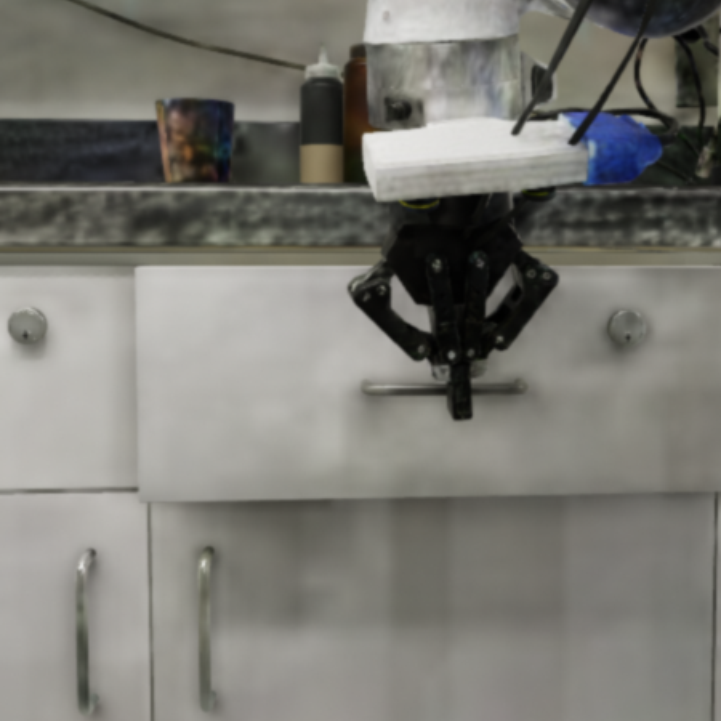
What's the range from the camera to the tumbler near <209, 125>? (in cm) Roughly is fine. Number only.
120
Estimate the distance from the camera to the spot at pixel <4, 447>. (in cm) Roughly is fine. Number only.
77
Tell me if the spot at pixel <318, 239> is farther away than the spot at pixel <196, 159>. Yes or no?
No.
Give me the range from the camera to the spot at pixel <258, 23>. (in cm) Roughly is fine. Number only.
133
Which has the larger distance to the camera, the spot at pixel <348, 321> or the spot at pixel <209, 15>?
spot at pixel <209, 15>
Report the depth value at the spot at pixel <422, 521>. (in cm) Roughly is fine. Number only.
77
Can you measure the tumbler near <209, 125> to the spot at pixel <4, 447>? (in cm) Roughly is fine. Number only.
54
